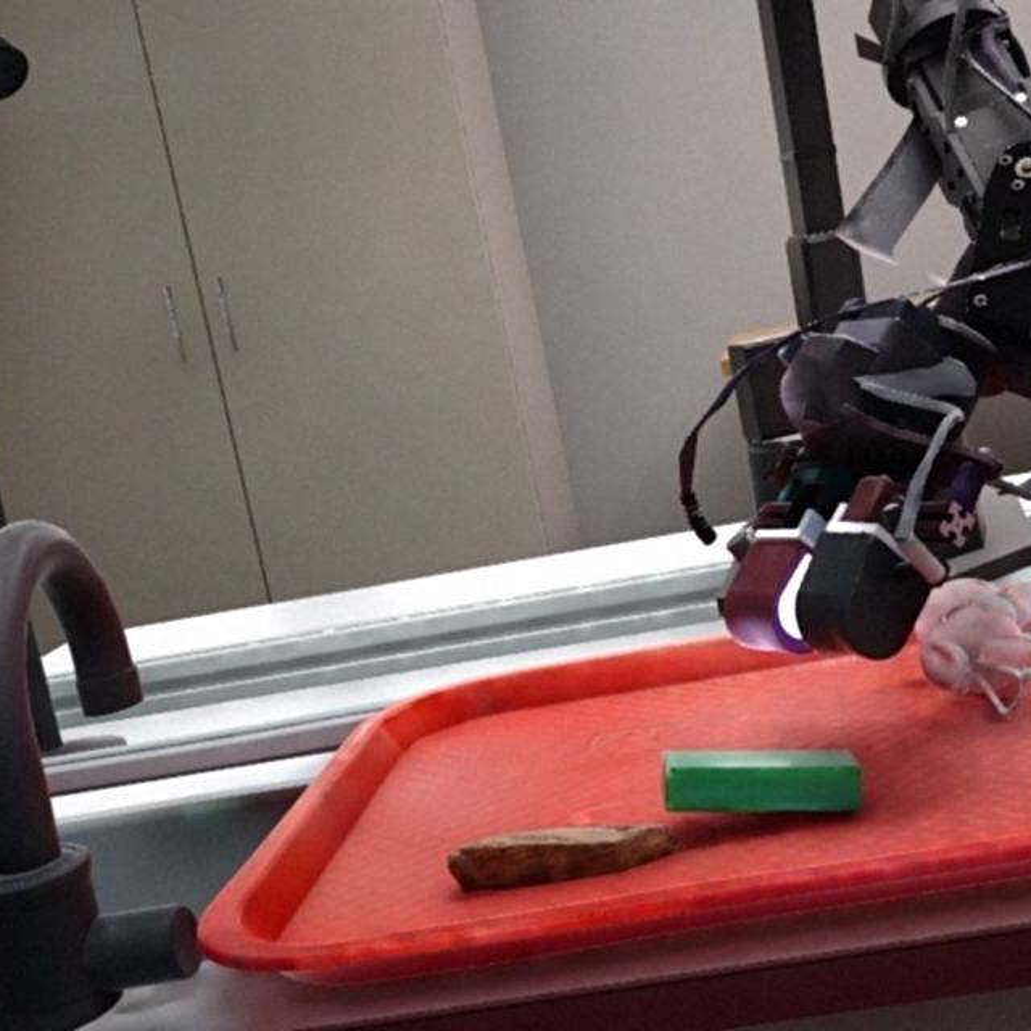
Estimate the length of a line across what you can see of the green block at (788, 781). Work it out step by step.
Physical size ≈ 6.2 cm
Edge pixels: (662, 781), (861, 781)
Size in the image = 861 − 662 = 199 px
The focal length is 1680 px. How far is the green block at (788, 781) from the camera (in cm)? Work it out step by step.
Depth = focal length × physical size ÷ size in the image = 1680 × 6.2 ÷ 199 = 52.3 cm
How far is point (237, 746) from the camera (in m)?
0.763
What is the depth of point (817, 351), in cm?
52.7
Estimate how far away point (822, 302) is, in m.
0.785
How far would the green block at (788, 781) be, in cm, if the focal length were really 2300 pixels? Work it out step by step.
Depth = focal length × physical size ÷ size in the image = 2300 × 6.2 ÷ 199 = 71.7 cm
